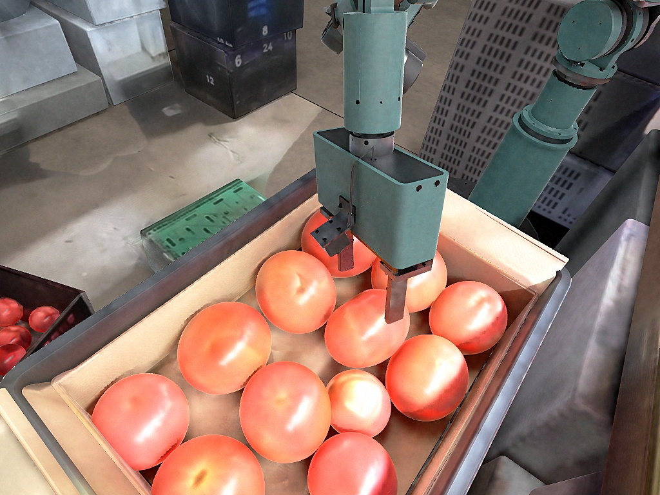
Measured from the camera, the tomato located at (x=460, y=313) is 46 centimeters away.
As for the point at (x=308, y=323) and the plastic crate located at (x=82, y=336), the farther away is the point at (x=308, y=323).
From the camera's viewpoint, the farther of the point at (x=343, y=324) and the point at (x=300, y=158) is the point at (x=300, y=158).
